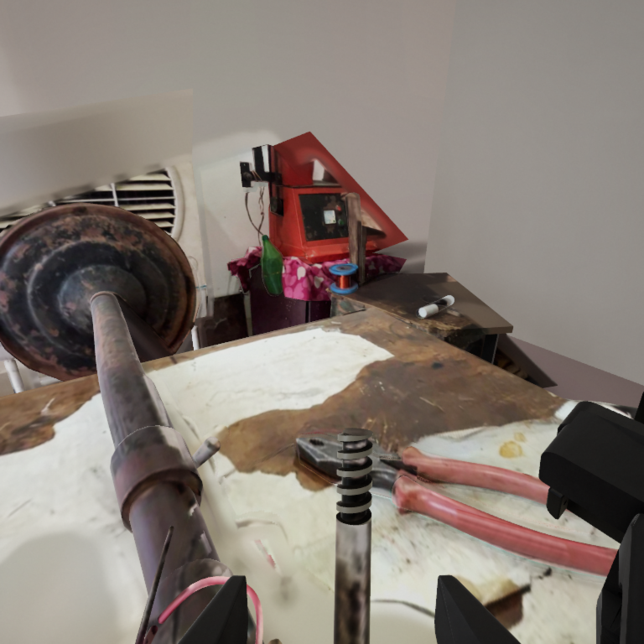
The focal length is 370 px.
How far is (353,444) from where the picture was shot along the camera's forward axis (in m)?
0.087

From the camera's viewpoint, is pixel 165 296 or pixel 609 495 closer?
pixel 609 495

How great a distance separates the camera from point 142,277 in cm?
81.8

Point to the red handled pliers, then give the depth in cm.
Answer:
[525, 539], 24.1 cm

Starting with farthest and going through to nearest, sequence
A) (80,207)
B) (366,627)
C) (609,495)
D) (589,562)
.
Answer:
(80,207)
(589,562)
(609,495)
(366,627)

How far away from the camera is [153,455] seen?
0.240m

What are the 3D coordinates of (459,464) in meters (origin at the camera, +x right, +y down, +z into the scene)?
(0.110, 0.115, 0.300)

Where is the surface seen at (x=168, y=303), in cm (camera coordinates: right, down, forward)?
(-35.8, -4.2, 87.1)

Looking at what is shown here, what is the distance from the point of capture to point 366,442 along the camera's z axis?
0.289ft

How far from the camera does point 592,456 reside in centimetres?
11.5

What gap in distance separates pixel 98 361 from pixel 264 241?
1.557m

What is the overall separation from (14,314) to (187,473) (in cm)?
72.6

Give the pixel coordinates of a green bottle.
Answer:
(274,270)

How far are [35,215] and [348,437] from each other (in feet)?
2.927

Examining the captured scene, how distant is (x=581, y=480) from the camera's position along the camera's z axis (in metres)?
0.116

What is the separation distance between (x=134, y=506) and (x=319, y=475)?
0.144 metres

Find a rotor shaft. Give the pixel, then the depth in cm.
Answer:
(352,522), 8.5 cm

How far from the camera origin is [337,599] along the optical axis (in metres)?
0.085

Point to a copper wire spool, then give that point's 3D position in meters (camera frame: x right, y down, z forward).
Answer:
[343, 284], at (0.105, -0.183, 1.837)

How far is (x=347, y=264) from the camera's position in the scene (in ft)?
6.379

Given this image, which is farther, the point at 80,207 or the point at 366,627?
the point at 80,207
